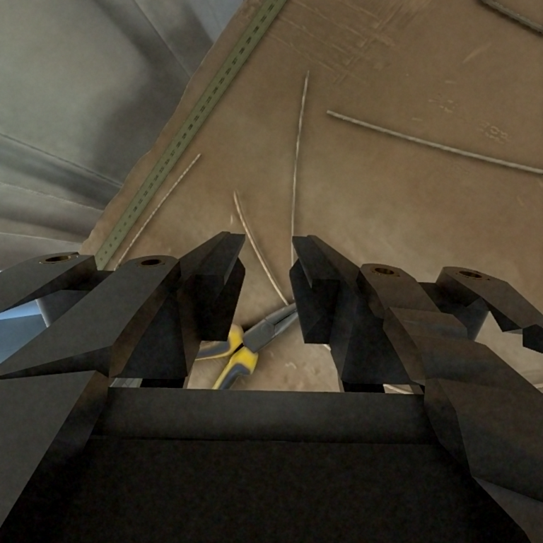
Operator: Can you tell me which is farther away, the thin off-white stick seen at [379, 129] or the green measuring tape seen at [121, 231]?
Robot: The green measuring tape is the farther one.
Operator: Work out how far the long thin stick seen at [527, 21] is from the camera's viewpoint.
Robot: 13.8 centimetres from the camera.
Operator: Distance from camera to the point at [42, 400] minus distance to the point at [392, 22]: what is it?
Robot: My estimate is -14.4 centimetres.
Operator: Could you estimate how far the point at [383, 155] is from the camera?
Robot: Its depth is about 16.3 centimetres.
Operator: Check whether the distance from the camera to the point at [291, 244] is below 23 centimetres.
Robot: yes
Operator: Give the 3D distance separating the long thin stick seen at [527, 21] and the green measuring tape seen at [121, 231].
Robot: Straight line: 36.2 centimetres.
